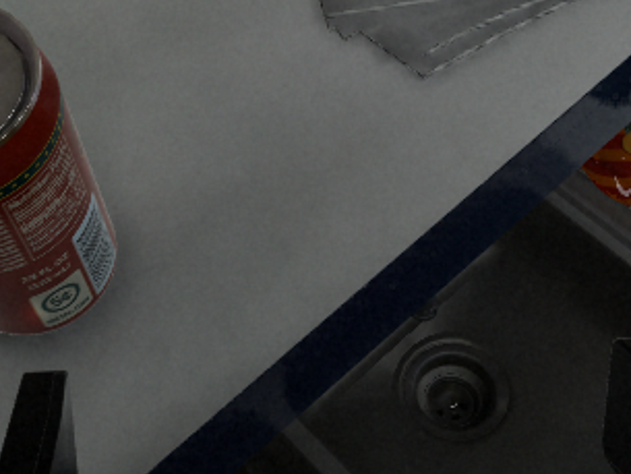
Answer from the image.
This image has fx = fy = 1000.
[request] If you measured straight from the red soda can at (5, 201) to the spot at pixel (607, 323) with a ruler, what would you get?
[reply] Taking depth into account, the red soda can at (5, 201) and the spot at pixel (607, 323) are 982 mm apart.
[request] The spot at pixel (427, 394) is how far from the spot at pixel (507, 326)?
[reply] Measured point to point, the spot at pixel (507, 326) and the spot at pixel (427, 394) are 119 mm apart.
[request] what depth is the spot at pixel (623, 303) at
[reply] The scene depth at the spot at pixel (623, 303) is 1109 mm.
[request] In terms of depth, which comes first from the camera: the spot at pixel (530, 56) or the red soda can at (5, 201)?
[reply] Weighing the spot at pixel (530, 56) against the red soda can at (5, 201) for camera distance, the nearer is the red soda can at (5, 201).
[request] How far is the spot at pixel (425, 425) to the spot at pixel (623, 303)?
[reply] distance from the spot at pixel (425, 425) to the spot at pixel (623, 303) is roughly 246 mm
